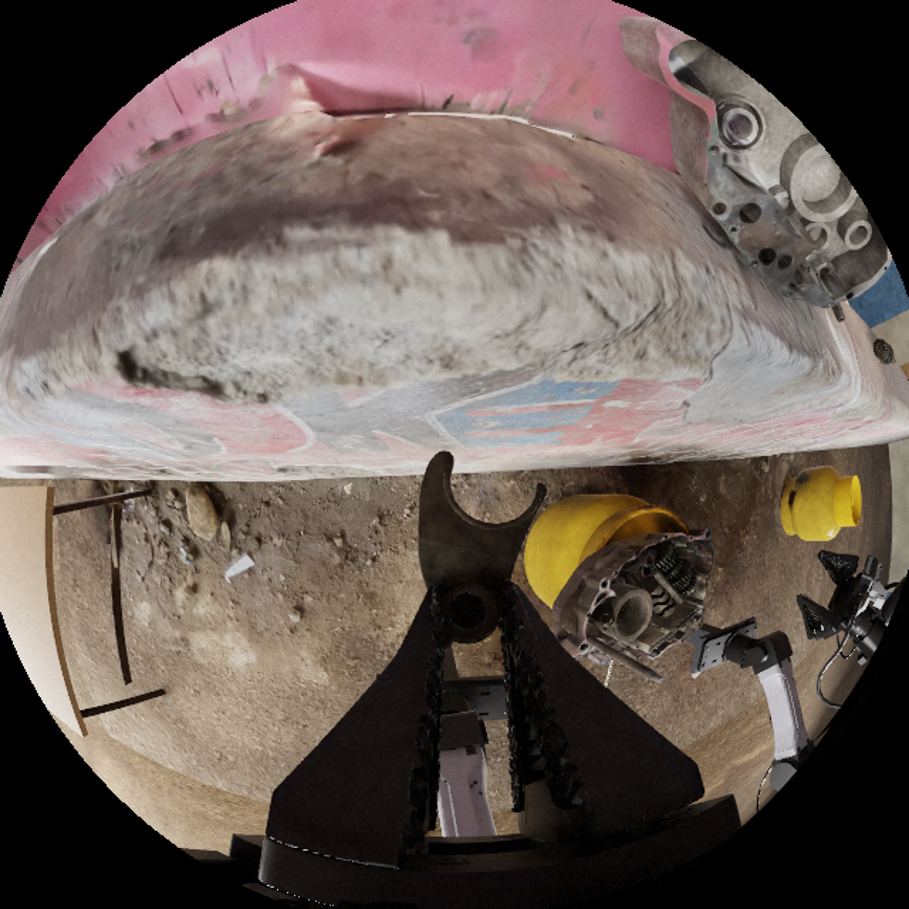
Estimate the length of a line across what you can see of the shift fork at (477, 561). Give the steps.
Physical size: about 3.1 cm
Edges: (417, 541), (512, 573)
Size in the image = sqrt((512 - 417)^2 + (573 - 541)^2) = 100 px
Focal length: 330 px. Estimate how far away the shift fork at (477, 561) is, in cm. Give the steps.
Distance = focal length * physical size / size in the image = 330 * 3.1 / 100 = 10.2 cm
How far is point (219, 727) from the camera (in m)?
0.527
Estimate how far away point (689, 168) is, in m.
0.104
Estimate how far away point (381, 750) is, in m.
0.036
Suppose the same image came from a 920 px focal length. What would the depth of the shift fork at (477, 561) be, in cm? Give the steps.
Distance = focal length * physical size / size in the image = 920 * 3.1 / 100 = 28.5 cm
